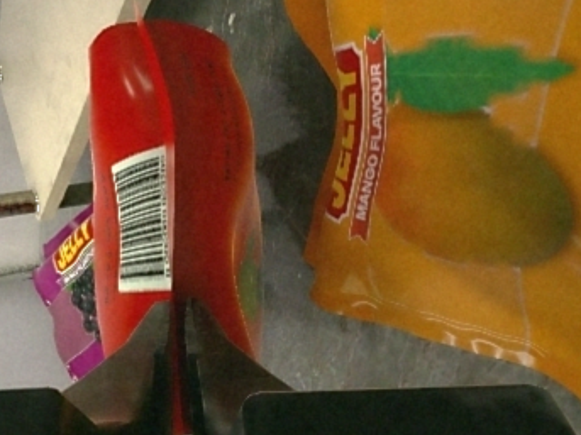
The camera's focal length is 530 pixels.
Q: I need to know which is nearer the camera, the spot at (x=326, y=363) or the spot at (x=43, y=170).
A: the spot at (x=326, y=363)
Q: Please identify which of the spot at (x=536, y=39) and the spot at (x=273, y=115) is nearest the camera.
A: the spot at (x=536, y=39)
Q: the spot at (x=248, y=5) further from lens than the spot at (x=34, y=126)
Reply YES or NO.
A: NO
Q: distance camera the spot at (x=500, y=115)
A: 137 millimeters
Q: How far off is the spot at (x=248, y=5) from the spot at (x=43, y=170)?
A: 282 millimeters
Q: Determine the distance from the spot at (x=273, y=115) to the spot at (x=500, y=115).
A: 181 millimeters
